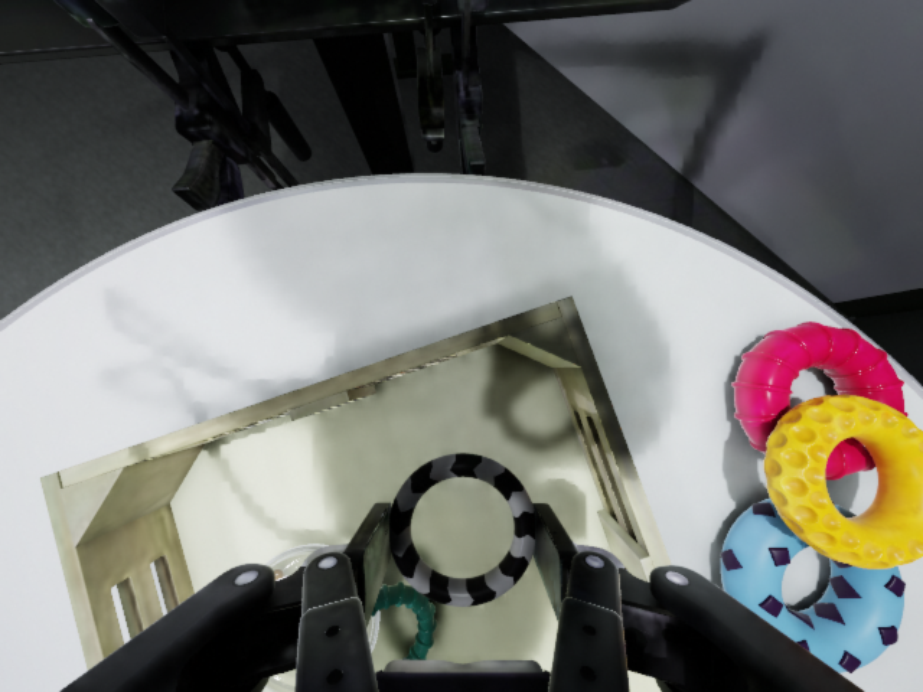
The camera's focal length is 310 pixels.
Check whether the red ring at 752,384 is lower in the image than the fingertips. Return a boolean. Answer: False.
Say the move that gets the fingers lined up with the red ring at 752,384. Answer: Right: 176 millimetres; up: 55 millimetres.
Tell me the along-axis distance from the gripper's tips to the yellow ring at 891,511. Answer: Roughly 32 millimetres.
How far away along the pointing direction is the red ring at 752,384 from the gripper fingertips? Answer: Roughly 53 millimetres.
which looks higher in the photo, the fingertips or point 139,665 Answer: The fingertips.
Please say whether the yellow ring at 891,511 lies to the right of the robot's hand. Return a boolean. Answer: True
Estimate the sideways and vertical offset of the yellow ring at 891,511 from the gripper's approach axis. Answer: Right: 227 millimetres; down: 10 millimetres.
